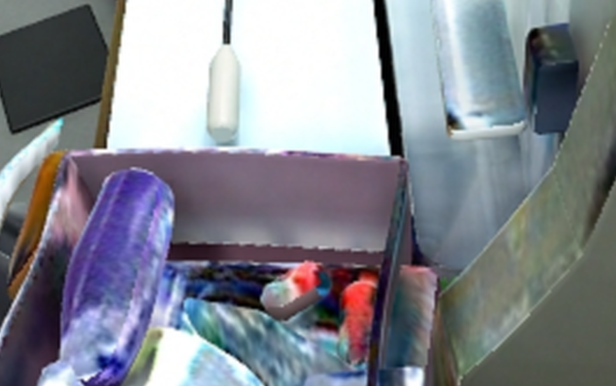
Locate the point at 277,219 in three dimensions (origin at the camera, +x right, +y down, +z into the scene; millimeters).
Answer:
(-9, 8, 286)

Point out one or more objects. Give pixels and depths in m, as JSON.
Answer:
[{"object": "sewing machine reverse lever", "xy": [470, 91], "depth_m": 0.218}, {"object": "purple handled screwdriver", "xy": [96, 359], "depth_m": 0.216}]

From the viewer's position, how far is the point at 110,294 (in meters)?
0.227

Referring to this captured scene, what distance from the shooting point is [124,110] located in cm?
35.5

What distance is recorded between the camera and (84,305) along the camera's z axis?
0.740ft

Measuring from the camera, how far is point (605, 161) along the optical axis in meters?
0.170

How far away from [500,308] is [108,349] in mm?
93

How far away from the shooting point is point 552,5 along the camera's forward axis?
238 mm

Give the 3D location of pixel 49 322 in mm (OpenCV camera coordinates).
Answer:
(-70, 35, 250)

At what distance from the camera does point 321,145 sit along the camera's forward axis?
328 millimetres

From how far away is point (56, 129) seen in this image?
0.287 m

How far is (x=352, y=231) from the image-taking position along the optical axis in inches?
11.16
